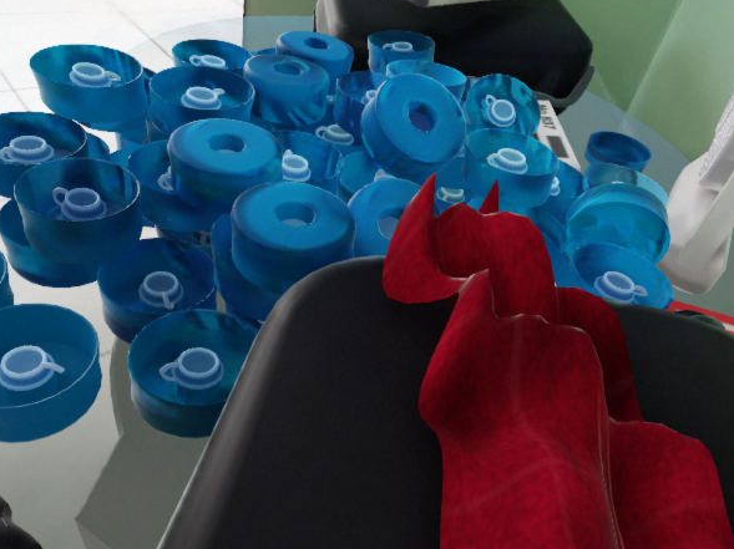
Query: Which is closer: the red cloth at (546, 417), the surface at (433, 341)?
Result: The red cloth at (546, 417) is nearer the lens.
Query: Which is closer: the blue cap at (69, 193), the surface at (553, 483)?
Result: The surface at (553, 483) is nearer the lens.
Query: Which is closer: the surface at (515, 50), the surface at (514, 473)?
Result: The surface at (514, 473) is nearer the lens.
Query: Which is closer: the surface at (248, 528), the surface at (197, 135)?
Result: The surface at (248, 528) is nearer the lens.
